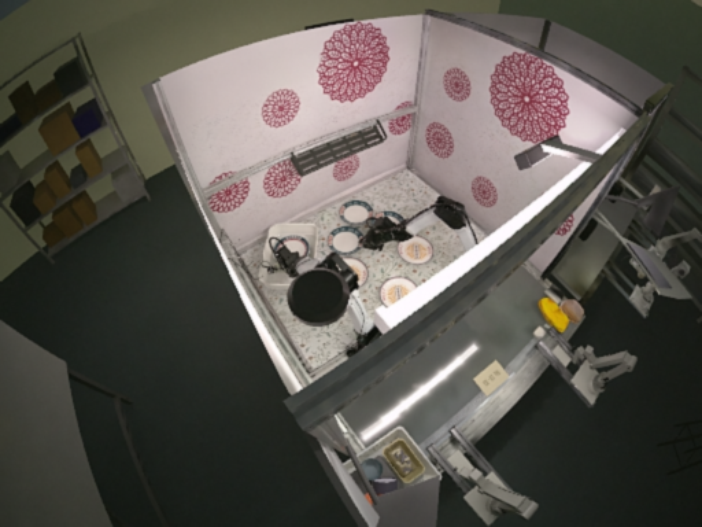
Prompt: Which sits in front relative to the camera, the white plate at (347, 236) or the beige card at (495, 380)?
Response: The beige card

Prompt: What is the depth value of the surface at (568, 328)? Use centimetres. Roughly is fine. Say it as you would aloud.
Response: One hundred twenty-seven centimetres

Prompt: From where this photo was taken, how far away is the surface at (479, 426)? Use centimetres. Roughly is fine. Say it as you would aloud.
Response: One hundred six centimetres

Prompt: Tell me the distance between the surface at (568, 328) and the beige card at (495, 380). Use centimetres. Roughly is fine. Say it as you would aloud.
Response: Forty-nine centimetres

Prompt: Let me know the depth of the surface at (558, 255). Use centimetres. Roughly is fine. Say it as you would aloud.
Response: One hundred twenty-seven centimetres

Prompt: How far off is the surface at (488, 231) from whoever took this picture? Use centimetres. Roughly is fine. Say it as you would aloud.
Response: One hundred sixty-four centimetres

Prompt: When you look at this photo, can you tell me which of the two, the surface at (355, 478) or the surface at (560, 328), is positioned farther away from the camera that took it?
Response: The surface at (560, 328)

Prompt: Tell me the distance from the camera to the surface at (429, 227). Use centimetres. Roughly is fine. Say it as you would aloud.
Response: One hundred sixty-two centimetres

